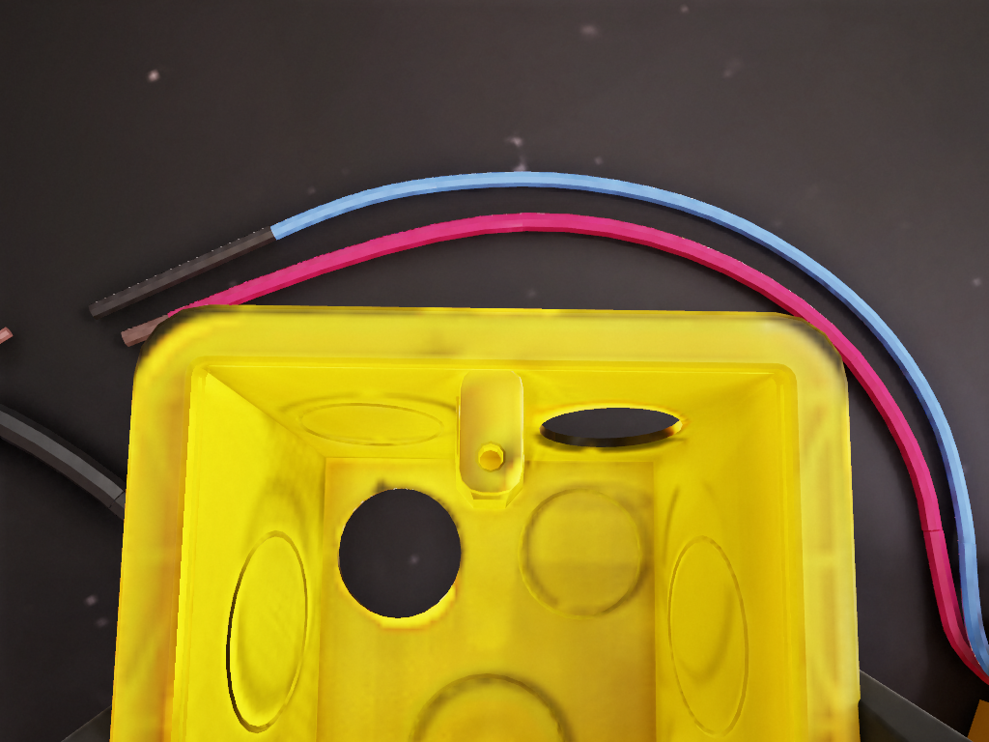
To touch the black power cable, the robot must shift its gripper 0.087 meters to the left, 0.001 meters up and 0.071 meters forward.
